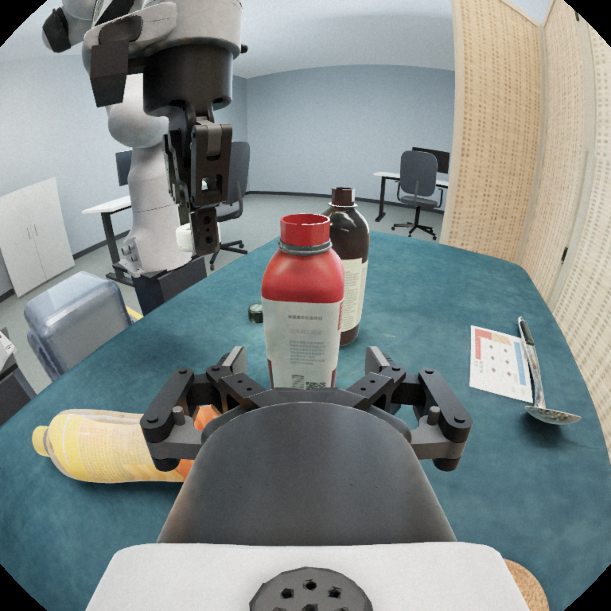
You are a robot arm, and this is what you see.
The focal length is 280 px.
Operator: From where the camera stands, is the silver ladle at [562, 418] or pixel [562, 430] closer?
Robot: The silver ladle at [562, 418].
Operator: Need the camera-distance difference: the white printed card at [498, 360] minus pixel [78, 385].
Robot: 4.7 cm.
Operator: distance from camera to the red white juice bottle at [293, 272]?
Robot: 18.0 cm.
Operator: depth from camera for pixel [561, 173]
Robot: 49.8 cm.
Operator: Check whether the distance from the camera to pixel [434, 474] is below 9 cm. Return a boolean.
Robot: False
Operator: How far do you reckon the silver ladle at [562, 418] is from the red white juice bottle at [293, 272]?
Robot: 29.2 cm.
Operator: depth of pixel [53, 305]
Robot: 37.6 cm.
Operator: Pixel [323, 451] and pixel [214, 277]: which of them is farther from the lens?
Robot: Pixel [214, 277].
